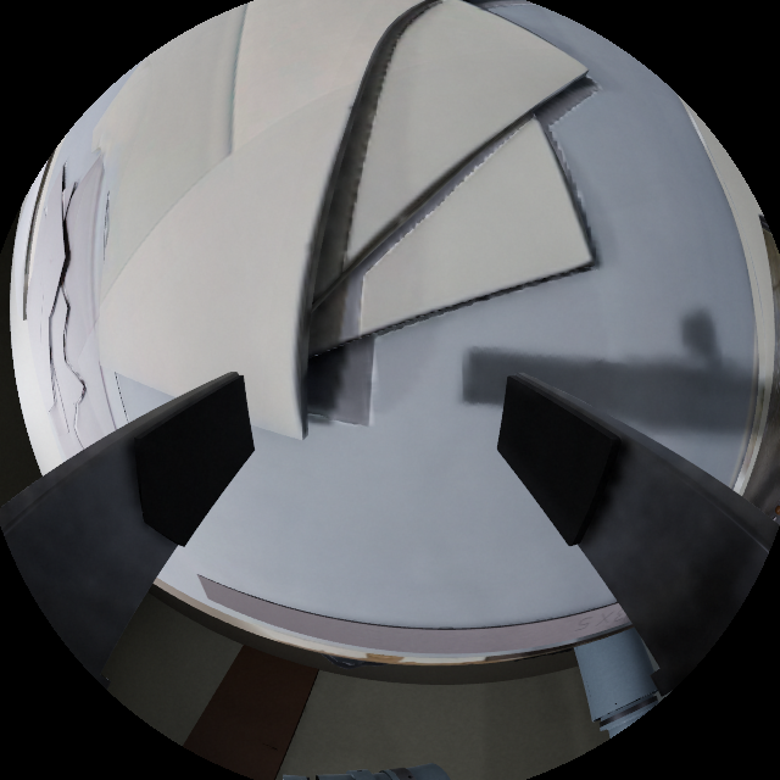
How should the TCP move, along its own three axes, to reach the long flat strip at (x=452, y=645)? right 2.8 in; down 11.1 in; forward 1.4 in
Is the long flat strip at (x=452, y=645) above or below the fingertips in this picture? below
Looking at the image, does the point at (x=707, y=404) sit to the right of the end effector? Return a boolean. true
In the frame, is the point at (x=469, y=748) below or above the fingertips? below
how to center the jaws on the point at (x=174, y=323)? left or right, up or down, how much left 5.4 in; up 1.4 in
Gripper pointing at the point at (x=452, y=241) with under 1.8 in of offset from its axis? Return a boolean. false
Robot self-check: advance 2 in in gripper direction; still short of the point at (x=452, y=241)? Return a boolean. true
